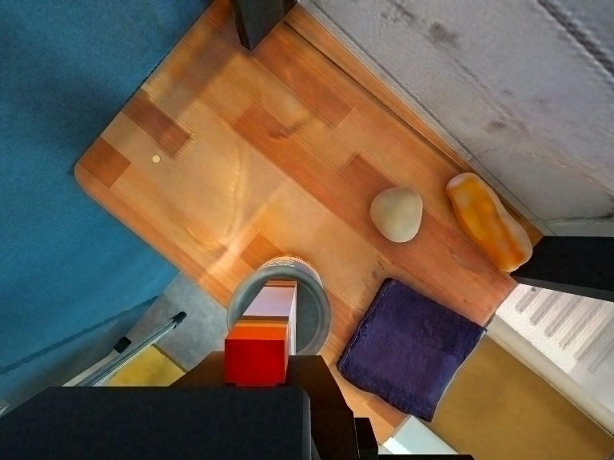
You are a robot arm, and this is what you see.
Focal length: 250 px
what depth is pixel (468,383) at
13.2 in

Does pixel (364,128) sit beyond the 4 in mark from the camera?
yes

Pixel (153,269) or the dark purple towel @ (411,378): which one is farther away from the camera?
pixel (153,269)

